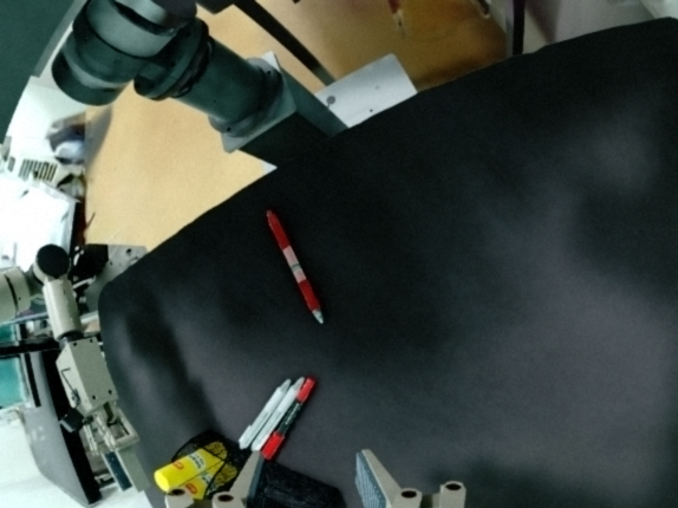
Q: Robot, how far forward along the tool axis is the yellow glue stick at <197, 460> from your fingertips? In inches, please. Just the number.
A: 10
Q: If the gripper were to line up with the yellow glue stick at <197, 460>, would it shift left or right?
A: left
Q: How far do I shift left or right to line up with the red retractable pen at <281, 235>? In inches, please. Just the number. Count right as positive.
A: -1
